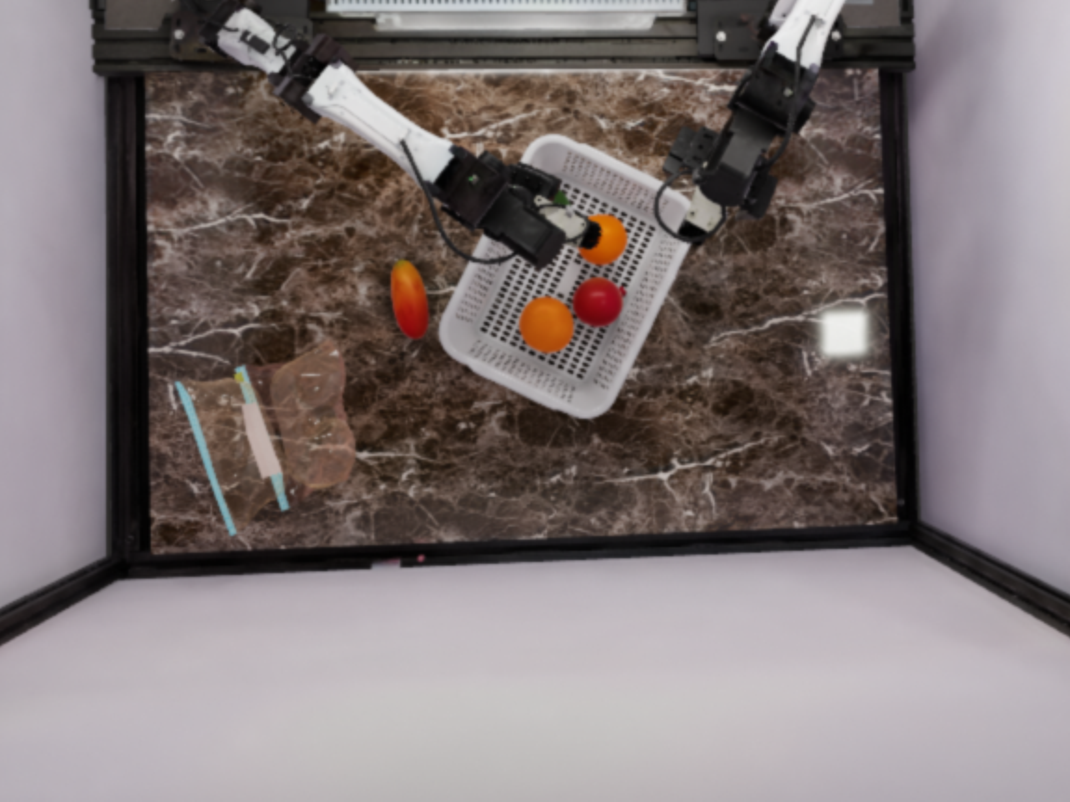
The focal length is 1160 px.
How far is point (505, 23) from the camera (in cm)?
175.3
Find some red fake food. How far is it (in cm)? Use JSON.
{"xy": [594, 307], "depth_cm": 166.4}
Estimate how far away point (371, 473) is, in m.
1.701
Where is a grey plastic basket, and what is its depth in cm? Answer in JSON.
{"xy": [598, 401], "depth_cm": 164.7}
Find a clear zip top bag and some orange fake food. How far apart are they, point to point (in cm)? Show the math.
Clear zip top bag: pixel (227, 427), depth: about 156.5 cm
Orange fake food: pixel (551, 326), depth: about 166.7 cm
Offset across the image: about 44.8 cm
Depth offset = 166.7 - 156.5 = 10.2 cm
Straight-line distance = sqrt(offset across the image^2 + depth offset^2) = sqrt(44.8^2 + 10.2^2) = 45.9 cm
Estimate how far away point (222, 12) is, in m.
1.561
